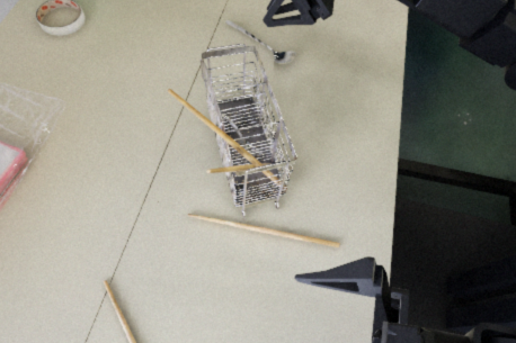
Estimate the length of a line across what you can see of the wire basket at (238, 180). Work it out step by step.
Real size ≈ 23.7 cm
Edge pixels: (228, 45), (271, 201)
Size in the image = sqrt((271 - 228)^2 + (201 - 45)^2) = 162 px
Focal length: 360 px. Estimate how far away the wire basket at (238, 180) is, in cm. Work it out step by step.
Depth = focal length * real size / size in the image = 360 * 23.7 / 162 = 52.7 cm
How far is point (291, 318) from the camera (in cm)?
50.4
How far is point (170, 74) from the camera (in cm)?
67.4
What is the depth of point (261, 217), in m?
0.566
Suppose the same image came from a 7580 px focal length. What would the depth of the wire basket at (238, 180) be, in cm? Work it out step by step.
Depth = focal length * real size / size in the image = 7580 * 23.7 / 162 = 1108.9 cm
